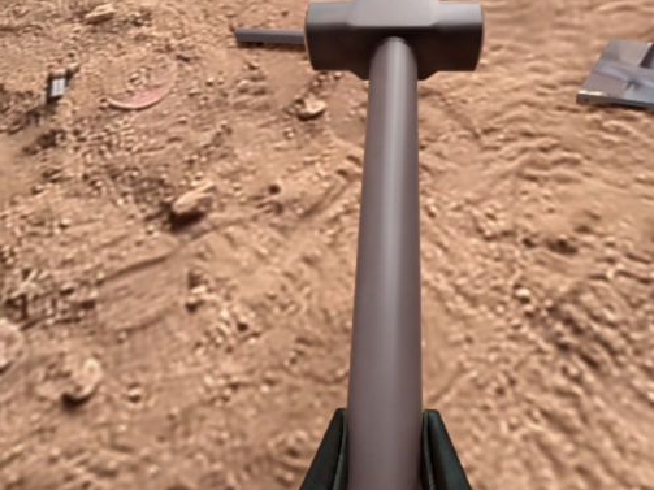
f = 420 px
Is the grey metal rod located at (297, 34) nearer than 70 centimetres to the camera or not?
Yes.
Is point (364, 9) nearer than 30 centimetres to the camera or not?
Yes.
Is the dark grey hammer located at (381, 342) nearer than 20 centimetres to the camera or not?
Yes.
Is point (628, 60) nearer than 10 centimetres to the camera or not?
No.
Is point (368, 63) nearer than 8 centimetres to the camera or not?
No.
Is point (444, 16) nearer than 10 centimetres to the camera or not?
No.
